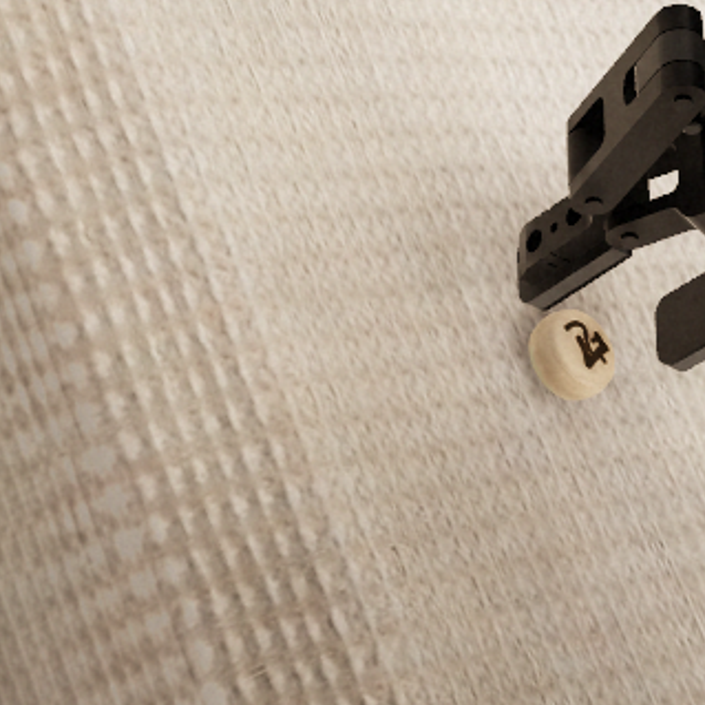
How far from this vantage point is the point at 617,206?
795mm

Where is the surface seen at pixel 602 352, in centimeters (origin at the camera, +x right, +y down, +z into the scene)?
(6.8, 0.0, 85.8)

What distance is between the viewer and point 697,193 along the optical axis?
0.78m

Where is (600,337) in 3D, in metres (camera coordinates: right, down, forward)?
(0.068, -0.004, 0.860)

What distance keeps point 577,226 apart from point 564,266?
0.01 m

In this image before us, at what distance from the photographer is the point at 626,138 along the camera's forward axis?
2.494 ft

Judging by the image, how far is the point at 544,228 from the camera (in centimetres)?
81.9

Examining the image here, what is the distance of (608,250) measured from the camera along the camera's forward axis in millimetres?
805

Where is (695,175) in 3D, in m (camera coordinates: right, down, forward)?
(0.086, -0.044, 0.786)

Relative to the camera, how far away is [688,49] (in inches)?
29.41

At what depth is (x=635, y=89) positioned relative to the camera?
0.77 meters

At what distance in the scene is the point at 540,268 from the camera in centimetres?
82.0

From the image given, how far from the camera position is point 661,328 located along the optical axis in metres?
0.86
